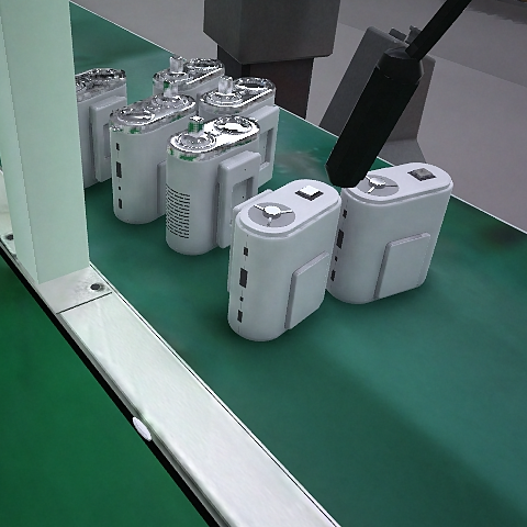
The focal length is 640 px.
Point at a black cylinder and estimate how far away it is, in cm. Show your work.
Pixel: (343, 164)
Edge pixels: (371, 74), (410, 97)
Apparent size = sqrt((410 - 371)^2 + (97 - 74)^2) = 45 px
Actual size: about 1.1 cm
Distance from the camera = focal length * actual size / apparent size = 640 * 1.1 / 45 = 15.6 cm
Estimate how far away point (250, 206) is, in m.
0.36
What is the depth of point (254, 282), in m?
0.35
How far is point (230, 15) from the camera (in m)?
0.94
